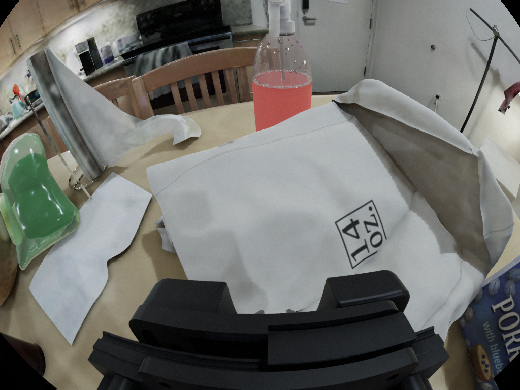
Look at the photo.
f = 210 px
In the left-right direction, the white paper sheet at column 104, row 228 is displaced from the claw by 10.1 inches left.
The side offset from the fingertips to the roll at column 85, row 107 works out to 12.4 inches left.
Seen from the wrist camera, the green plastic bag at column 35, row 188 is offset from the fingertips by 14.9 inches left.
